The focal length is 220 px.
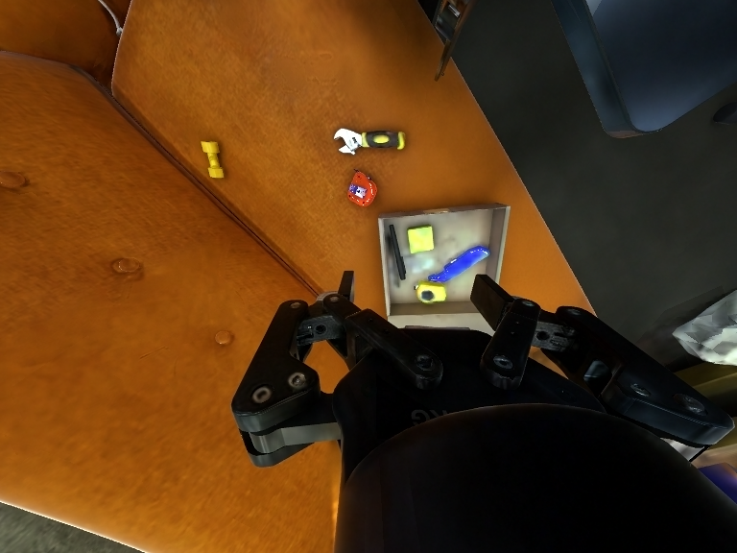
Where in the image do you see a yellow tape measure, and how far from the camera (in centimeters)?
(427, 294), 52.1 centimeters

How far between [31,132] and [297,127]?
1.244 feet

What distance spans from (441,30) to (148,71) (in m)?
0.563

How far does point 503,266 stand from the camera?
1.650 feet

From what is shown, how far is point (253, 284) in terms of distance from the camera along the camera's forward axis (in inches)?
17.73

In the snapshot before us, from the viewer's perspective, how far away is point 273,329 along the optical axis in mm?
89

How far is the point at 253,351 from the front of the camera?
412mm

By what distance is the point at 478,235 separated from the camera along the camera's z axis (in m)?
0.474

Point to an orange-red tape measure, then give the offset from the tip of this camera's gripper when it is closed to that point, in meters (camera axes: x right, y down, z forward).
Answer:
(361, 182), offset (-0.046, -0.185, 0.258)

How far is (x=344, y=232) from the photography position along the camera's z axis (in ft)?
1.669

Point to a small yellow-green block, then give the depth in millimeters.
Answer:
[423, 235], 465 millimeters

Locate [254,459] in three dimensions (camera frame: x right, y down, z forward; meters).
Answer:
(-0.036, 0.057, 0.068)

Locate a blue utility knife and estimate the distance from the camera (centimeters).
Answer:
(466, 257), 47.9 centimeters

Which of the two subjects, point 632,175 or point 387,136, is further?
point 632,175

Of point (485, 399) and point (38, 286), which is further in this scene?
point (38, 286)

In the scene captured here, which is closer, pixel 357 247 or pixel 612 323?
pixel 357 247

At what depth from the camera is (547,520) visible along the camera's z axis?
25 mm

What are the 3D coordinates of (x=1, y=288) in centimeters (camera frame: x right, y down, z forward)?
(-45.5, 1.5, 26.8)

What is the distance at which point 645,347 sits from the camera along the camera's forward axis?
1074mm

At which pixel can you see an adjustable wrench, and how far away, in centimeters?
[387, 139], 40.1 centimeters

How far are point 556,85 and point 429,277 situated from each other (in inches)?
31.33

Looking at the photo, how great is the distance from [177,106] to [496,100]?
90.1cm
